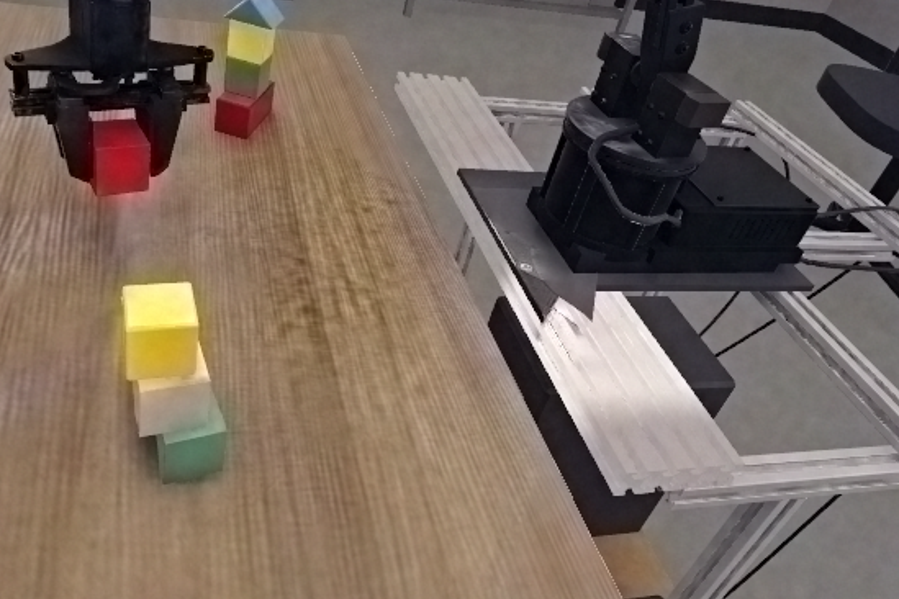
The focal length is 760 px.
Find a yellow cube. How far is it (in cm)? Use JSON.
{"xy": [146, 311], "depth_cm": 31.7}
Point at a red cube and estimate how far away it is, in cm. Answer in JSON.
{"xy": [123, 162], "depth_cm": 40.6}
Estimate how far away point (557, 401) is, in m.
0.83
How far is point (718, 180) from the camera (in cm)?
56.1
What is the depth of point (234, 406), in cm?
40.2
